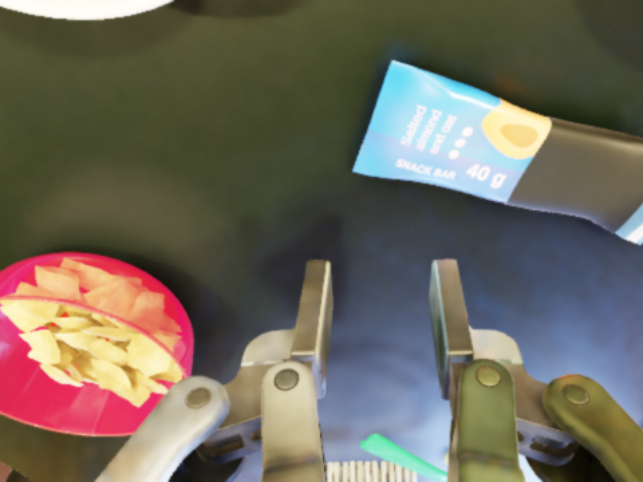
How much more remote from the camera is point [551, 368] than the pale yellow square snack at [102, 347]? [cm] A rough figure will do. 5 centimetres
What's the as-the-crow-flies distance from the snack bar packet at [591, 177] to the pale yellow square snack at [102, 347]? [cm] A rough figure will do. 25 centimetres
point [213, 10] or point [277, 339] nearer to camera Point [277, 339]
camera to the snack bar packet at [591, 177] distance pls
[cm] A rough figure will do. 19 centimetres
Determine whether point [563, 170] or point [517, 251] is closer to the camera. Point [563, 170]
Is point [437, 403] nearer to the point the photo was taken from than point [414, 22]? No
